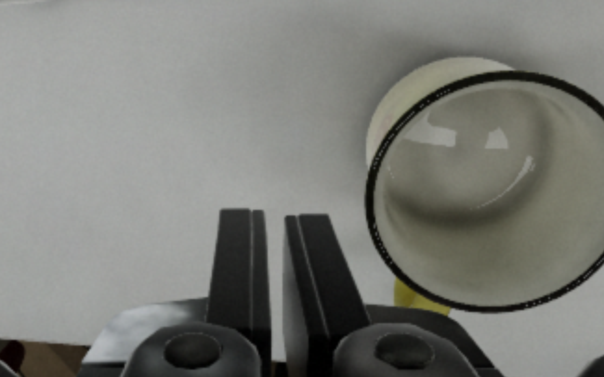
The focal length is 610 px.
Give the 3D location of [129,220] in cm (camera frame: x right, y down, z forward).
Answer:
(-9.9, 1.8, 34.6)

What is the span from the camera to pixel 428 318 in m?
0.073

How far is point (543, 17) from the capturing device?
302 millimetres

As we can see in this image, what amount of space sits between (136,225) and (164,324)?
0.954 feet

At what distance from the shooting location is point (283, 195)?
0.337 metres

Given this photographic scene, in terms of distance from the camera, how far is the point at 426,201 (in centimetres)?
32.3

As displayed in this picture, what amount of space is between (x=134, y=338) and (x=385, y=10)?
26.7cm

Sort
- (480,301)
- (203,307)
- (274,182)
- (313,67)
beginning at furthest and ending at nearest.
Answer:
(274,182), (313,67), (480,301), (203,307)

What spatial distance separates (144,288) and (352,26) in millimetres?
191

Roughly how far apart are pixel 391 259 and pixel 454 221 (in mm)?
85

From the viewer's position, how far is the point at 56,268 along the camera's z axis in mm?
358

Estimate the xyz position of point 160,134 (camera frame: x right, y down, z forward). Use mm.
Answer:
(-77, -29, 329)

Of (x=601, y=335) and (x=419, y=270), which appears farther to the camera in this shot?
(x=601, y=335)

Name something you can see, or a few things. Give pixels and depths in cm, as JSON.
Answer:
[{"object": "yellow mug", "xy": [536, 155], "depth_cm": 31.2}]

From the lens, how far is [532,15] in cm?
30.1

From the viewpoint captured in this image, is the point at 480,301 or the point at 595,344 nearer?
the point at 480,301

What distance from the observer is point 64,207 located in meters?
0.345

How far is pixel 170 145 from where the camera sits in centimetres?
33.0
